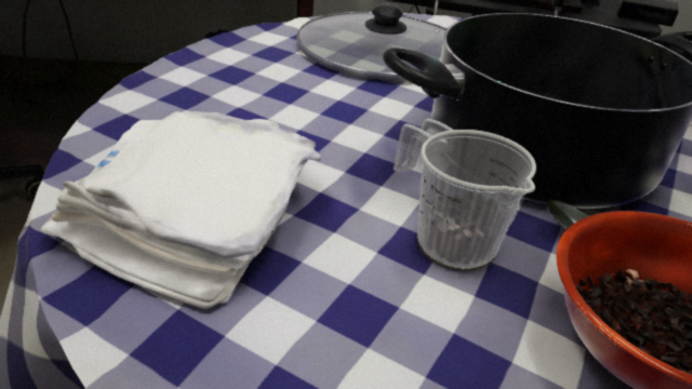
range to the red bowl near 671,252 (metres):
0.428
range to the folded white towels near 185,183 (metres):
0.442
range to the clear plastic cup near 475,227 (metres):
0.412
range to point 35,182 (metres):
1.622
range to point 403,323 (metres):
0.394
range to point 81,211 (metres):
0.416
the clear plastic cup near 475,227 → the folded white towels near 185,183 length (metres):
0.223
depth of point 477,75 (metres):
0.498
